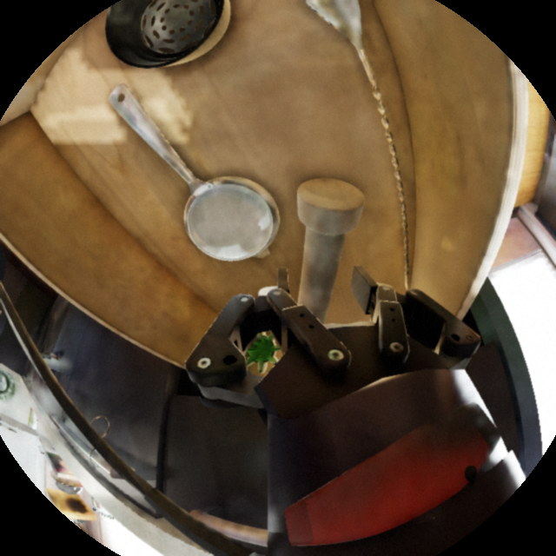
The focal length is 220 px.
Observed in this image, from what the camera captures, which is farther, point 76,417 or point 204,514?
point 204,514

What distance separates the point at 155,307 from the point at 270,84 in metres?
0.198

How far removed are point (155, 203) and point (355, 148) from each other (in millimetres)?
153

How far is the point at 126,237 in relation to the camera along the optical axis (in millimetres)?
165

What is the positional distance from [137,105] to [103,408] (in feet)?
1.247

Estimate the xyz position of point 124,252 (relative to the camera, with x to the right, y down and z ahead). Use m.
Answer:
(-0.136, -0.023, 0.161)

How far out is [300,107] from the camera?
10.1cm

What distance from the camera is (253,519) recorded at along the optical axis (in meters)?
0.096

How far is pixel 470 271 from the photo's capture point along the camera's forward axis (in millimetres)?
92

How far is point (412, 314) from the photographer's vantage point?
4.76 inches

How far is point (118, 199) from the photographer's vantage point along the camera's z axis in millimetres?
142

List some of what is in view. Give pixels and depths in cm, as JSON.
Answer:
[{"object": "wooden pounder", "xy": [321, 258], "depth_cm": 15.1}, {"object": "bar spoon", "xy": [363, 56], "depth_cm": 6.8}, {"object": "metal strainer", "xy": [250, 220], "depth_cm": 13.8}, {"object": "black basket", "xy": [154, 62], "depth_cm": 6.1}]

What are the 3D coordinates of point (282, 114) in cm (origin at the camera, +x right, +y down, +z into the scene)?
(0.3, -9.6, 10.5)

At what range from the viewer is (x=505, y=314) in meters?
0.109

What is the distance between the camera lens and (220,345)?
0.086m

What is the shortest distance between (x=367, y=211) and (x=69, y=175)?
24.9 centimetres

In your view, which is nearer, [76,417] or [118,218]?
[76,417]

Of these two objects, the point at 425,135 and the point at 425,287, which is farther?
the point at 425,287
